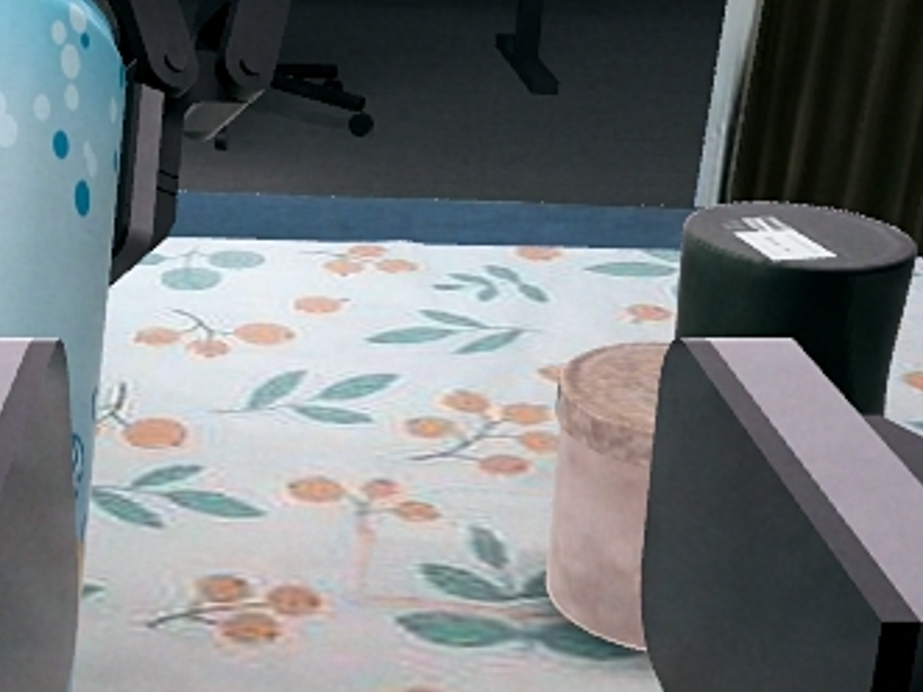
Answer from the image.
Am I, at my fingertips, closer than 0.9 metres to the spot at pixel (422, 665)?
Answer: yes
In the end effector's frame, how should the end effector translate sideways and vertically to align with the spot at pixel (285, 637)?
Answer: right by 0.001 metres; down by 0.226 metres
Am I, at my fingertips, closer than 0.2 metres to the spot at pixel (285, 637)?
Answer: no
